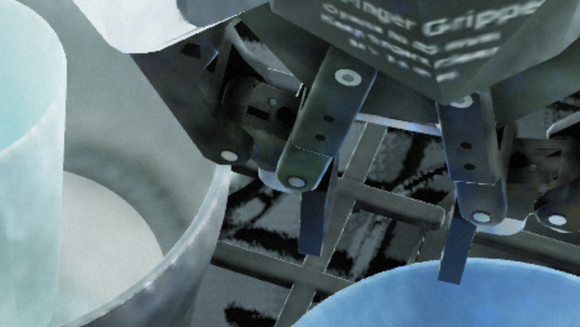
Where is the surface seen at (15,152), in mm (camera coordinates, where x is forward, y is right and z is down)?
(437, -87, -3)

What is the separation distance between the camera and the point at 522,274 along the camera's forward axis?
0.488 metres

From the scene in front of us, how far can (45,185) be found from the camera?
0.468m

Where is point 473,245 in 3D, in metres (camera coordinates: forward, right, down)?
(0.622, 0.082, 0.037)

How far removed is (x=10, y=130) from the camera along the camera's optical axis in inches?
20.49

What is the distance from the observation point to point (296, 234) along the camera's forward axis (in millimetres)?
661

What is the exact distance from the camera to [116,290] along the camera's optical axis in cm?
55.5

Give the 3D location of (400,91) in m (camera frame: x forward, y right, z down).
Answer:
(0.322, 0.025, -0.017)

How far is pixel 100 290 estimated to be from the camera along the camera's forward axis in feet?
1.822

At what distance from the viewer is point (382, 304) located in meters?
0.491

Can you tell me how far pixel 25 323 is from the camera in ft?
1.712

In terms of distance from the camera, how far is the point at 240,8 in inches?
8.33

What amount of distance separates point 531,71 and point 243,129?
0.081 m
